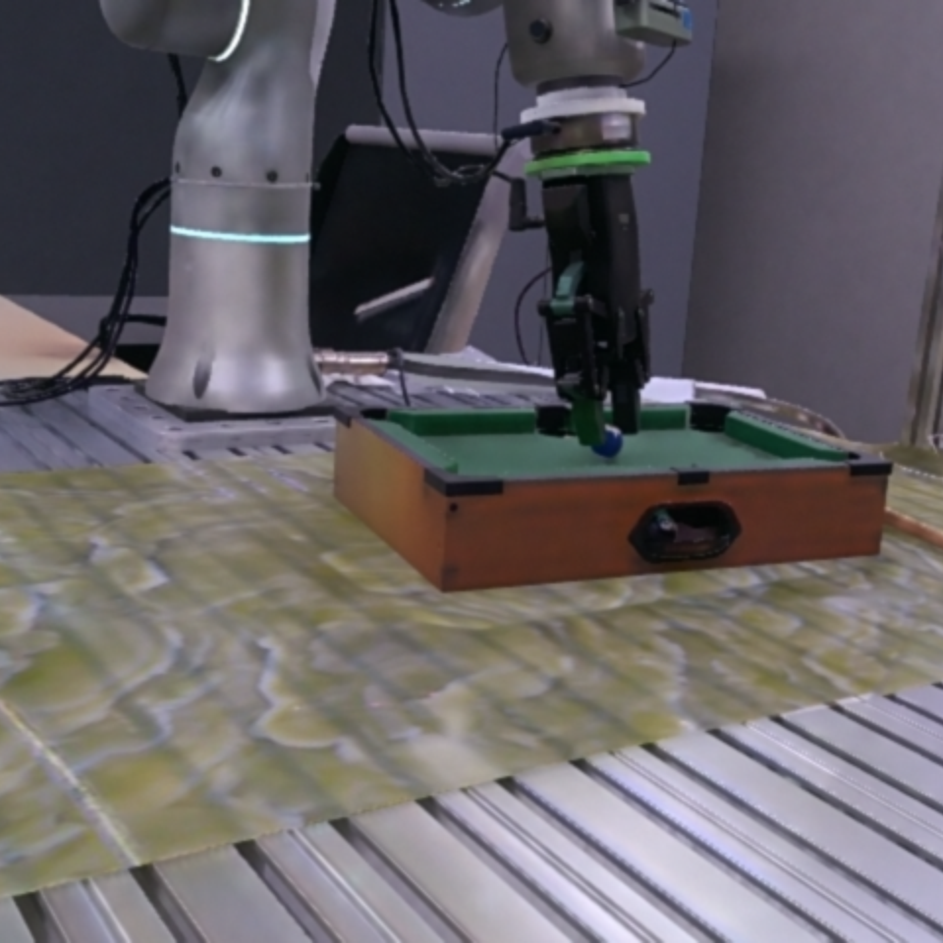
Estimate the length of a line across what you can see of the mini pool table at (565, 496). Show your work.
True span ≈ 40.1 cm
Edges: (337, 499), (885, 493)
Span in the image = √((885 - 337)² + (499 - 493)²) = 548 px
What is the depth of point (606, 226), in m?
0.935
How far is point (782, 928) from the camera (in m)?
0.492
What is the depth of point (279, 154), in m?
1.169
